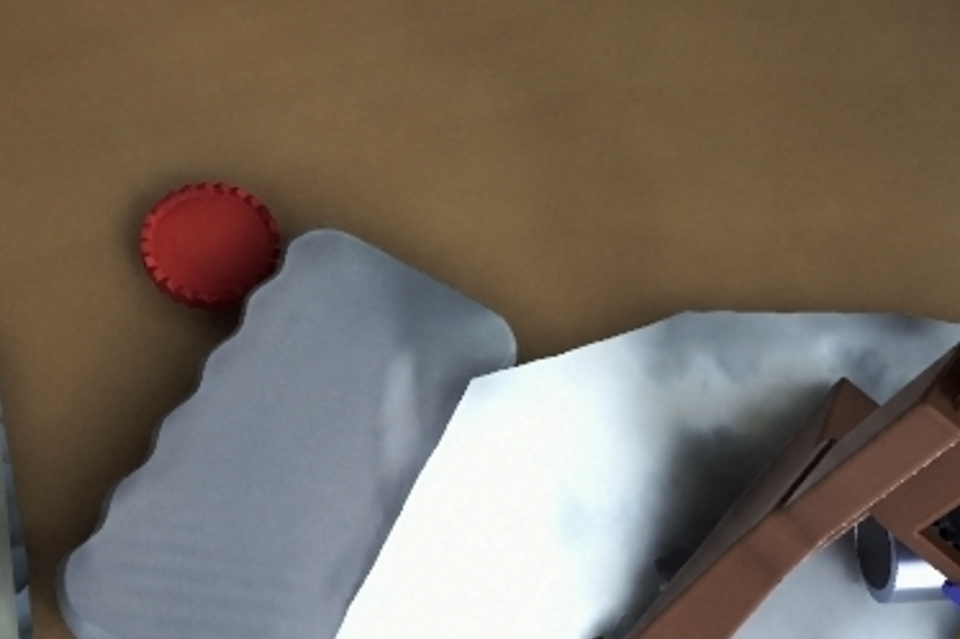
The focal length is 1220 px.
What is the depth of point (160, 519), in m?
0.240
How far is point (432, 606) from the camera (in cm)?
24.3
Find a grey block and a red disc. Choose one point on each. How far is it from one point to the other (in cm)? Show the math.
Grey block: at (237, 470), depth ≈ 24.7 cm
Red disc: at (219, 234), depth ≈ 28.8 cm
Offset in the image plane ≈ 5.3 cm
Depth offset = 28.8 - 24.7 = 4.1 cm
Straight-line distance = √(offset in the image plane² + depth offset²) = √(5.3² + 4.1²) = 6.7 cm
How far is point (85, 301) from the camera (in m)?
0.281
